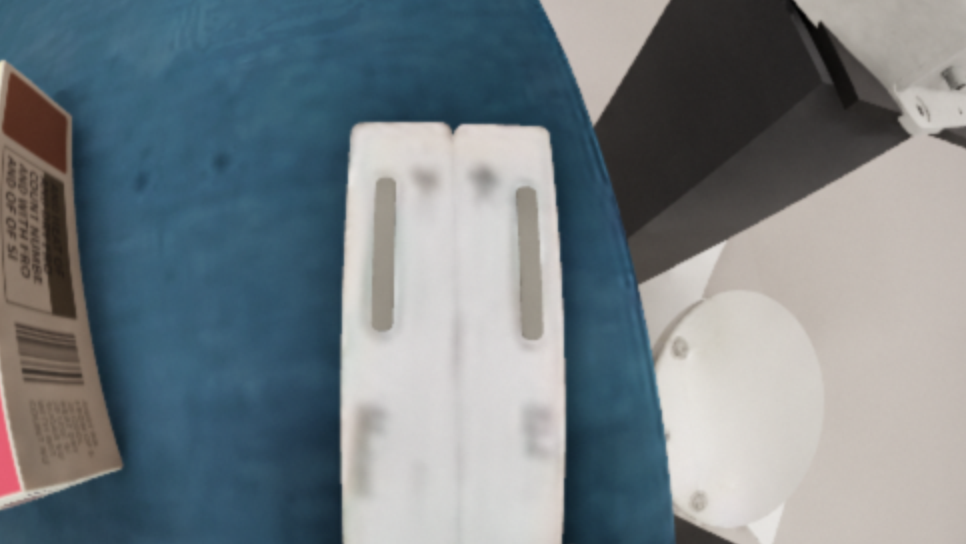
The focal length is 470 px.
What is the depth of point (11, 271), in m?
0.10
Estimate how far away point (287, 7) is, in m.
0.15
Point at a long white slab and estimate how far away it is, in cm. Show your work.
Pixel: (463, 413)
Endpoints: (342, 407), (563, 407)
Apparent size = 563 - 342 = 221 px
Actual size ≈ 5.8 cm
Depth = focal length * actual size / apparent size = 470 * 5.8 / 221 = 12.3 cm
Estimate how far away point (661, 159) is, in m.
0.34
